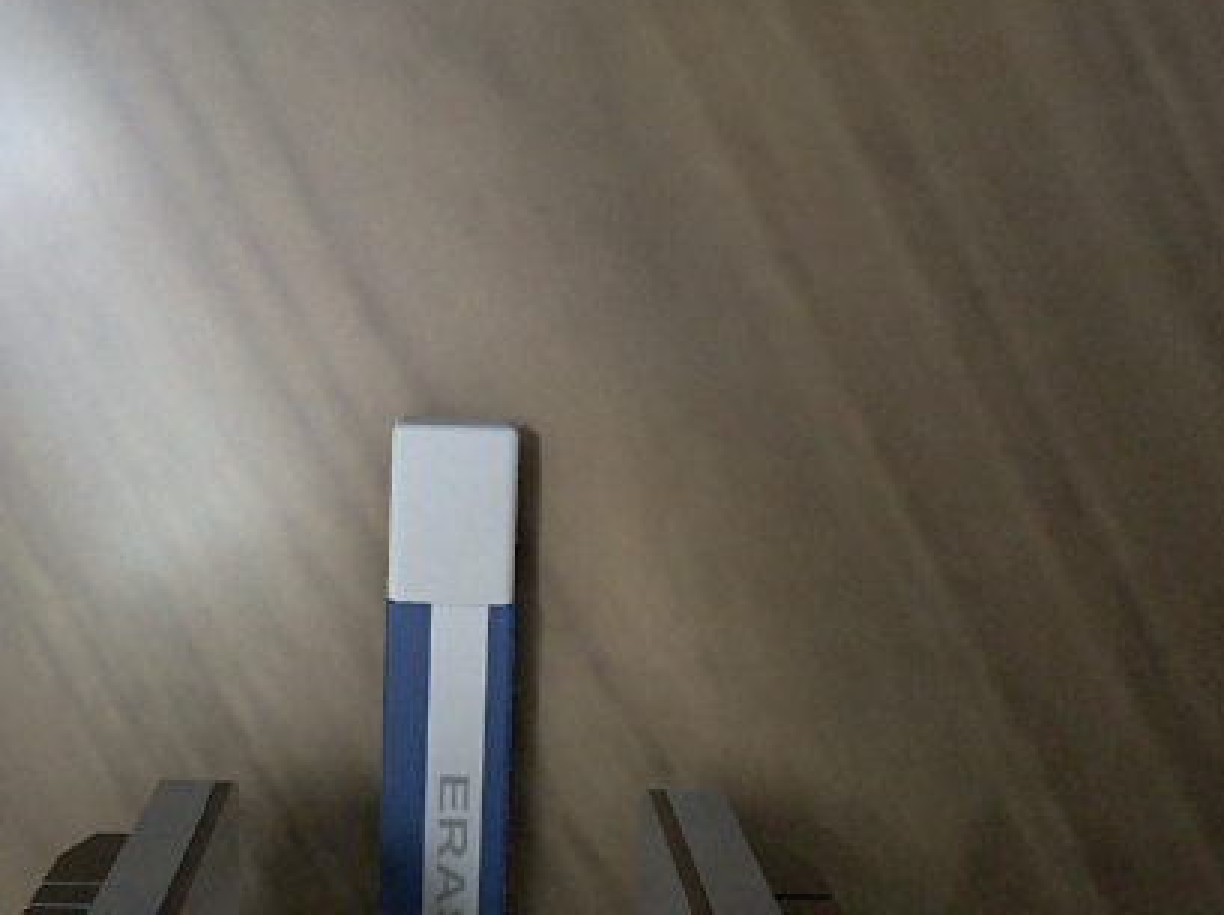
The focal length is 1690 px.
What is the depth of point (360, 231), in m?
0.163
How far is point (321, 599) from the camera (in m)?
0.168
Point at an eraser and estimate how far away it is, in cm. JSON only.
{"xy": [471, 479], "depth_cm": 15.9}
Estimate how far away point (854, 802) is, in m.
0.171
